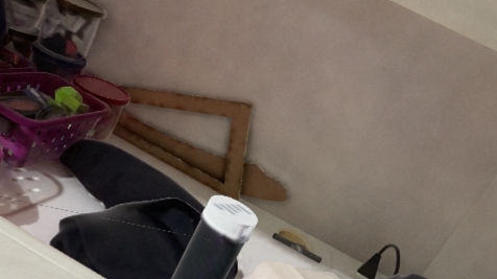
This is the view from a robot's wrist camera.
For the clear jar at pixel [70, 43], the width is 8.4 centimetres.
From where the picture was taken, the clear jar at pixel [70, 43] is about 79.4 centimetres away.
